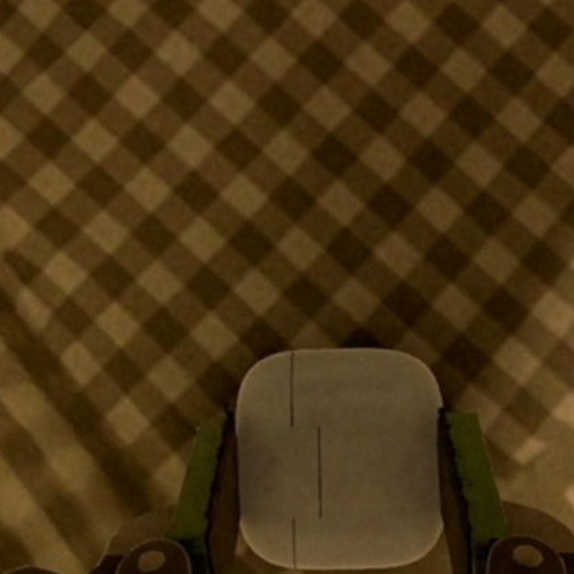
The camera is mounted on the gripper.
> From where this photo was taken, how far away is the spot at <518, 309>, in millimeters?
182
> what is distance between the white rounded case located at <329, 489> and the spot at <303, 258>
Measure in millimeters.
62
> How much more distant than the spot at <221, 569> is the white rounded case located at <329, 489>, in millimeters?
21
